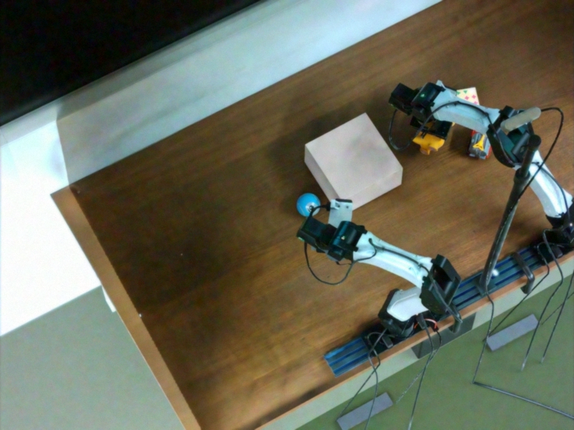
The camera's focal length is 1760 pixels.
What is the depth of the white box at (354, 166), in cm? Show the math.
Physical size ≈ 20.9 cm
Edges: (334, 129), (372, 199)
Apparent size = sqrt((372 - 334)^2 + (199 - 129)^2) = 80 px
Depth = focal length * physical size / apparent size = 1760 * 20.9 / 80 = 459.8 cm
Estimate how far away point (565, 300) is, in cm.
467.7
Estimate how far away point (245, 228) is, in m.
4.533
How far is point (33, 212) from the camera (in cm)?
462.0
